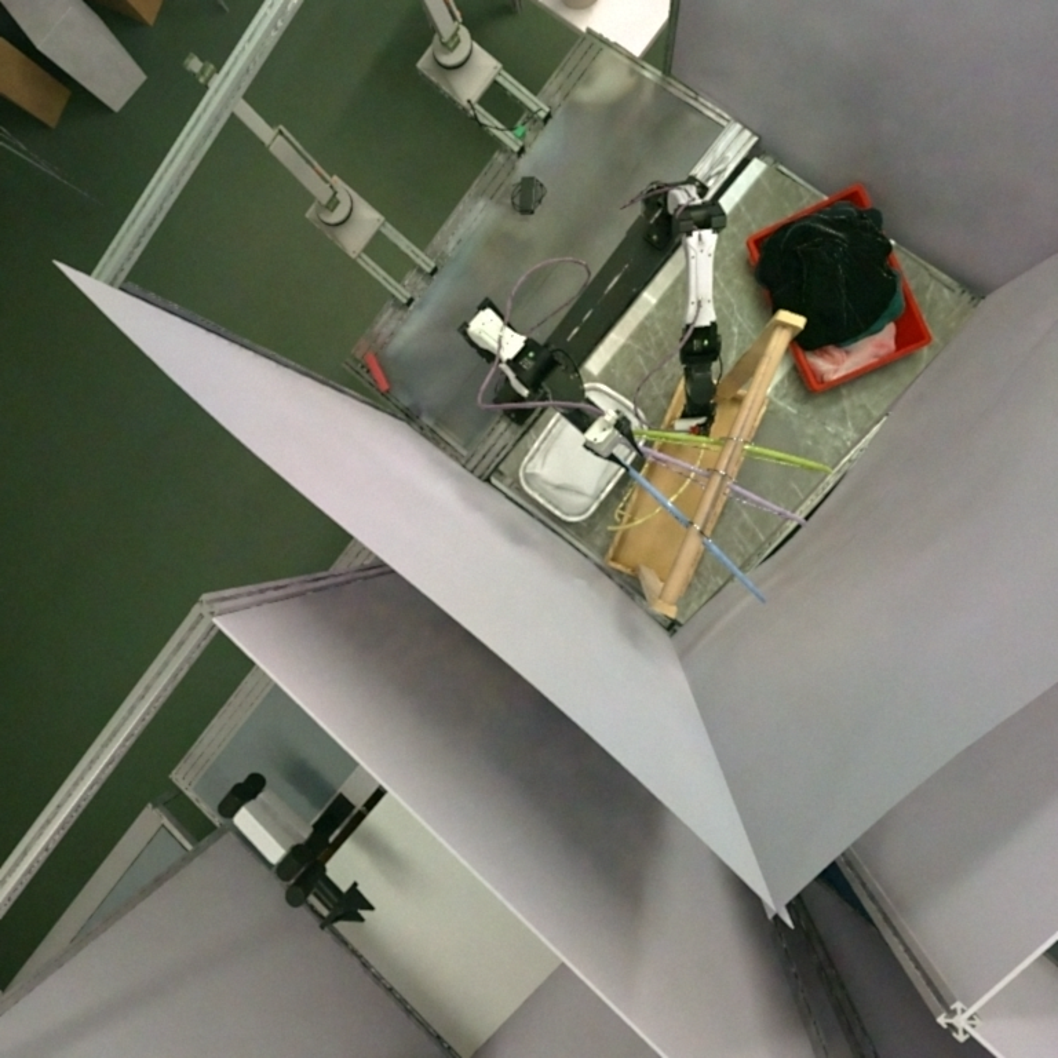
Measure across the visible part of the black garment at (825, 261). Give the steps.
True span ≈ 32.6 cm
Opposite edges: (807, 213), (854, 338)
Apparent span = √((854 - 807)² + (338 - 213)²) = 134 px
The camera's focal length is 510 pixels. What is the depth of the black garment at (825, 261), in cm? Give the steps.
Depth = focal length · true span / apparent span = 510 · 32.6 / 134 = 124.1 cm
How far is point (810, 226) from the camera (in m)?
1.212
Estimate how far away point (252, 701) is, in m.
1.680
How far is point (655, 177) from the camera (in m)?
1.426
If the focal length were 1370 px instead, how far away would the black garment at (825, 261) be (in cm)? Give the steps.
Depth = focal length · true span / apparent span = 1370 · 32.6 / 134 = 333.3 cm
